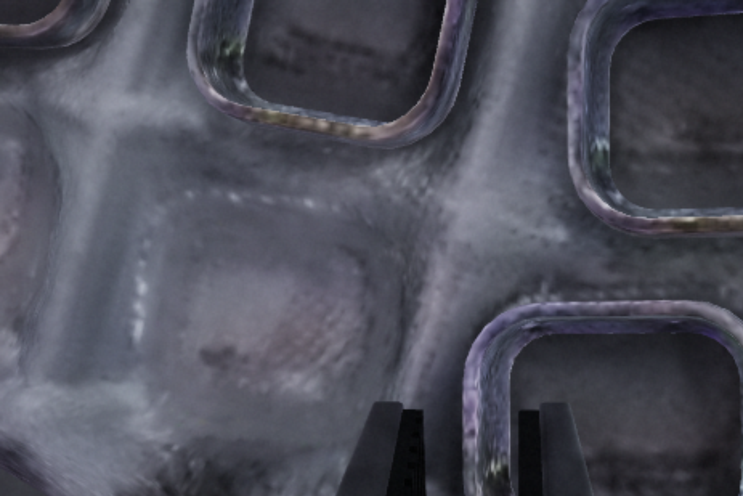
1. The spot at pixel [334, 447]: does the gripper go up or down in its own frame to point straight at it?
down
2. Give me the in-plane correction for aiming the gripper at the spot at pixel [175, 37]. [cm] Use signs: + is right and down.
[-5.6, -5.3]
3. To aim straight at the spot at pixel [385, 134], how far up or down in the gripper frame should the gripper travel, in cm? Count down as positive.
-4.2
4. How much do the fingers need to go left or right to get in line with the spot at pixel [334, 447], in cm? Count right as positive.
-2.6
